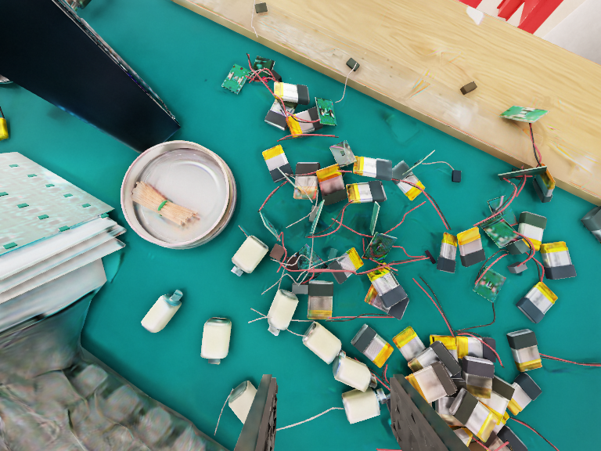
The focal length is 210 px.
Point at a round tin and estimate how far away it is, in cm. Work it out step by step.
Location: (170, 185)
Endpoints: (127, 169), (229, 220)
Apparent span = √((229 - 127)² + (220 - 169)²) = 114 px
Physical span ≈ 9.3 cm
Depth = focal length × physical span / apparent span = 210 × 9.3 / 114 = 17.1 cm
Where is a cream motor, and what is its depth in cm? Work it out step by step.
Location: (220, 348)
Endpoints: (213, 364), (218, 318)
Apparent span = √((218 - 213)² + (364 - 318)²) = 46 px
Physical span ≈ 3.5 cm
Depth = focal length × physical span / apparent span = 210 × 3.5 / 46 = 16.0 cm
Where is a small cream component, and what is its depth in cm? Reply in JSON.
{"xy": [245, 392], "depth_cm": 15.8}
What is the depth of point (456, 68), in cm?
19.2
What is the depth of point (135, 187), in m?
0.19
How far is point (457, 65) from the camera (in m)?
0.19
